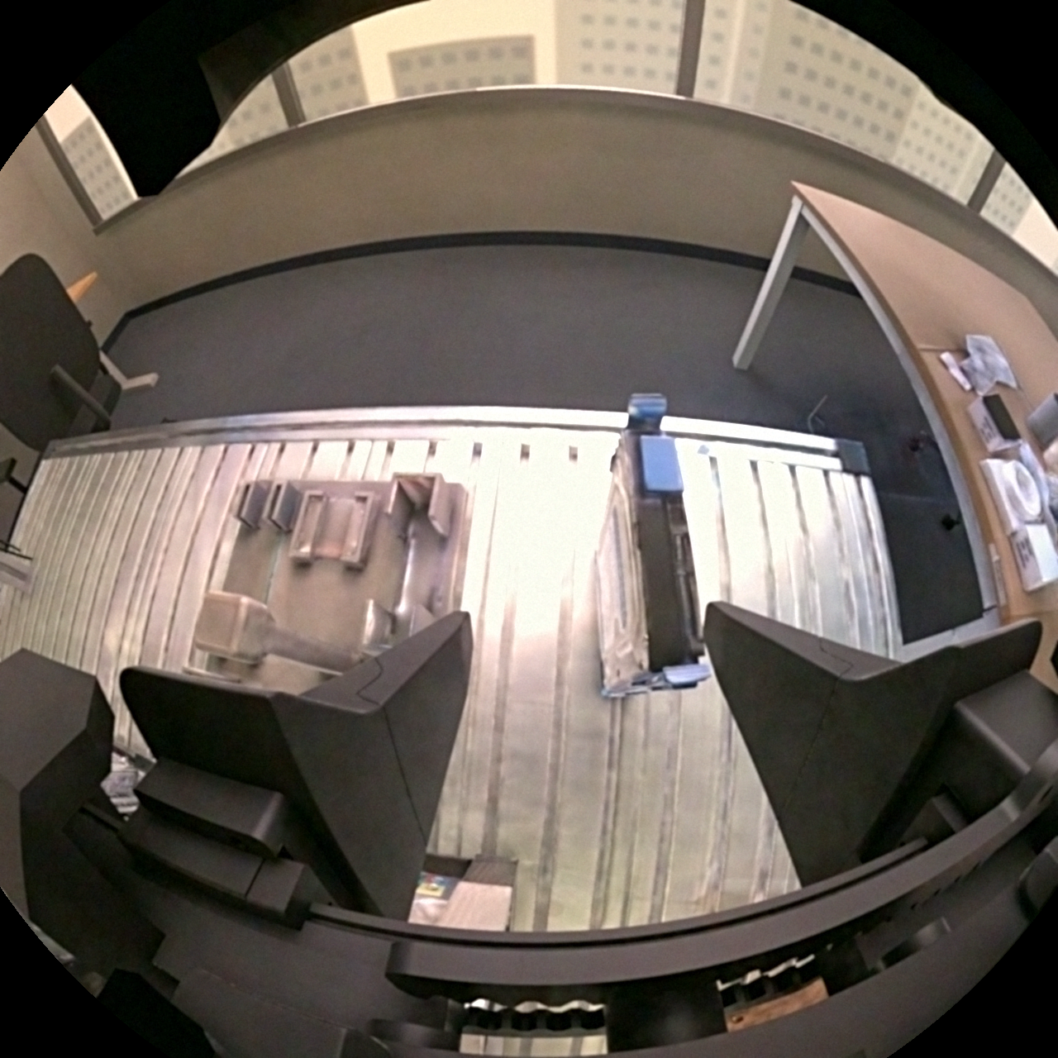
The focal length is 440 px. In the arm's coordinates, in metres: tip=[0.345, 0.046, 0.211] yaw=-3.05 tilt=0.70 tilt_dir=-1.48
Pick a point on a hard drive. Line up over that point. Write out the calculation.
Hard drive: at (637, 626)
Where the gripper would land: (562, 681)
Error right in the picture ≈ 0.023 m
Error up in the picture ≈ 0.010 m
Picture right, in the arm's axes = (cos(yaw), sin(yaw)) = (cos(-3.05), sin(-3.05)) = (-0.996, -0.091)
Picture up, in the arm's axes = (-sin(yaw), cos(yaw)) = (0.091, -0.996)
Move = error right × picture right + error up × picture up = 0.023 × (-0.996, -0.091) + 0.010 × (0.091, -0.996) = (-0.022, -0.012) m
Target = tip + move = (0.345, 0.046) + (-0.022, -0.012) = (0.323, 0.034) m
Distance to move = √((-0.022)² + (-0.012)²) = 0.025 m
Already lined up (within 0.02 m)? 0.025 ≥ 0.02, so no
